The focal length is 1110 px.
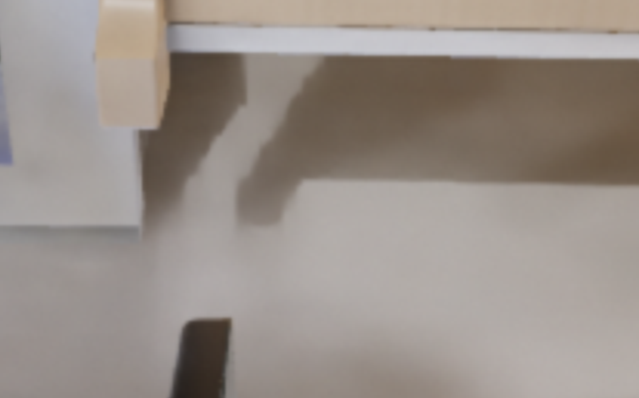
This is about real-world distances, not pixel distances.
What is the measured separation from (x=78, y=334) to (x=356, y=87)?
0.856ft

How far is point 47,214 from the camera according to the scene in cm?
46.4

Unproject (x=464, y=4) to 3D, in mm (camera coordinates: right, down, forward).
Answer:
(44, -59, 337)

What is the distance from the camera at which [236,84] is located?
24.47 inches

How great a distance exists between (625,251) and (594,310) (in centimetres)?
5.0

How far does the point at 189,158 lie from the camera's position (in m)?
0.543

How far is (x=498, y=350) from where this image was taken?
0.418 metres

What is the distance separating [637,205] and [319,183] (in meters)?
0.148

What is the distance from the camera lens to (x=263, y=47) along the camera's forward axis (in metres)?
0.342

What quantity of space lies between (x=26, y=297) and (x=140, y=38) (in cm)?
15.8

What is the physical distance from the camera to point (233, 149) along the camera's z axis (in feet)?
1.815

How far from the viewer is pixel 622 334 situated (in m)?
0.430

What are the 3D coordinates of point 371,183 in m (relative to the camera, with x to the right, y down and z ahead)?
(0.025, -0.007, 0.527)

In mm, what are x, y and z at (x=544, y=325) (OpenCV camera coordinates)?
(88, 49, 433)

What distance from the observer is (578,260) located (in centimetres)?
47.5

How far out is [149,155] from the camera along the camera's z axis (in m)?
0.545
